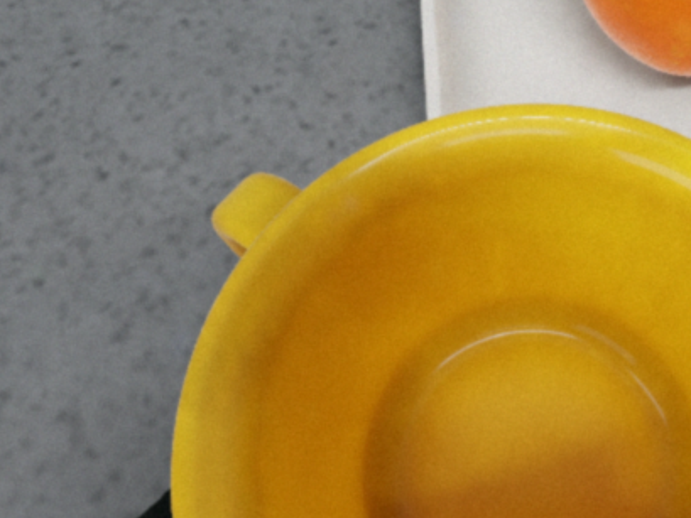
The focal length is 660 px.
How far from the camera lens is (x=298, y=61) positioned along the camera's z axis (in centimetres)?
21.7

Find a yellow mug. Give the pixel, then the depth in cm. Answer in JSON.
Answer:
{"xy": [526, 420], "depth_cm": 13.2}

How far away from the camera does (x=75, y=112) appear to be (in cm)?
22.8

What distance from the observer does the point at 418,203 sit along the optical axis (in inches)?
3.60

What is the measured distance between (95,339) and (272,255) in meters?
0.13

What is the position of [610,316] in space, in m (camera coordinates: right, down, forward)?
(0.054, 0.012, 0.127)

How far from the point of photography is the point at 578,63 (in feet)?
0.62

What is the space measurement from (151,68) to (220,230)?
0.15 meters

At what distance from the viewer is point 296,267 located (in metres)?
0.09

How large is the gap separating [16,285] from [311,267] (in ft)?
0.48

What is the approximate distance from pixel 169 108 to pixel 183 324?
7.0 cm

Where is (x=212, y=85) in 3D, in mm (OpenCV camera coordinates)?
(-37, -54, 221)

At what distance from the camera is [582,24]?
0.19 m

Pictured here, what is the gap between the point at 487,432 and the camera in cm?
13.3

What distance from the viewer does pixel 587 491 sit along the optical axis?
4.86 inches
